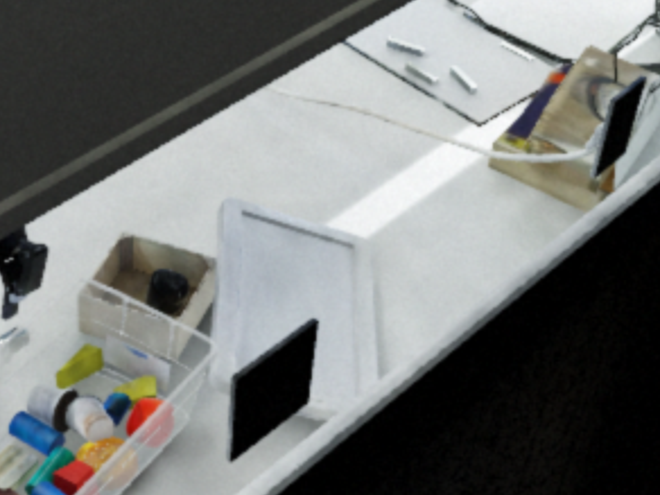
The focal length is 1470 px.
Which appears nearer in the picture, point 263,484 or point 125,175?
point 263,484

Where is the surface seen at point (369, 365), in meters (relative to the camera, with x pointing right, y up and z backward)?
(0.048, -0.143, -1.786)

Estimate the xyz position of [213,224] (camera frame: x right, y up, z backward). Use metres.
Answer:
(-0.157, 0.030, -1.983)

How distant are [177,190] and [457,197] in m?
0.392

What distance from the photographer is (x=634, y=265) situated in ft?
6.652

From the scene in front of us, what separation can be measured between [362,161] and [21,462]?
0.721 metres

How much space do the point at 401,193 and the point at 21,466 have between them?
27.71 inches

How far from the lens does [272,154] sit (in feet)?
6.917

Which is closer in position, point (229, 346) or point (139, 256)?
point (229, 346)

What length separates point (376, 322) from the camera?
1868 mm

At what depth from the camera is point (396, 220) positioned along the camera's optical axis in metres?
2.022

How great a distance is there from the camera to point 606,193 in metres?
2.029

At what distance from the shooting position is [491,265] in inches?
77.48

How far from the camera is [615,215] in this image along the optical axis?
1898mm

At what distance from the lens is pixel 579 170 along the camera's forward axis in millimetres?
2017

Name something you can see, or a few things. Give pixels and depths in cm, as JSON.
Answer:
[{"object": "clear plastic bin", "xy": [10, 369], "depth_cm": 164.4}]

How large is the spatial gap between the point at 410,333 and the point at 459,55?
2.069 ft

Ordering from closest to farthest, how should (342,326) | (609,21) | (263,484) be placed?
(263,484), (342,326), (609,21)
